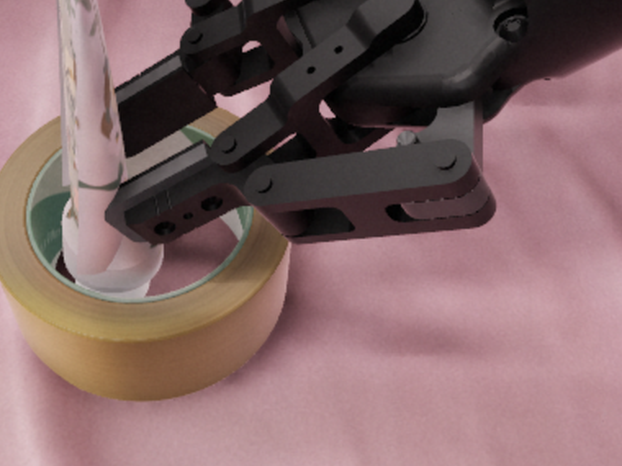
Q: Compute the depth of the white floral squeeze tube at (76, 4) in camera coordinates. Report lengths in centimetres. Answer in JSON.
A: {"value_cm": 17.2}
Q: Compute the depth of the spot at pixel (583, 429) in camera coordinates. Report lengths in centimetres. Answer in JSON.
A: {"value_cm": 30.9}
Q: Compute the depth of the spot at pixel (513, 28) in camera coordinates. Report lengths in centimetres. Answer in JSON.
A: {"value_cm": 20.8}
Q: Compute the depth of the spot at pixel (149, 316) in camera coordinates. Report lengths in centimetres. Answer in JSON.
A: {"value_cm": 26.6}
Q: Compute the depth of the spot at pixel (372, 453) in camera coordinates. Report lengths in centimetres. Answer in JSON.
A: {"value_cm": 29.7}
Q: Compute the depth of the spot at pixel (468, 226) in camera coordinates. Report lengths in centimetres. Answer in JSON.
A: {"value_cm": 21.3}
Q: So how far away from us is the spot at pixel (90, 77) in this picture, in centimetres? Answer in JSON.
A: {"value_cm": 19.2}
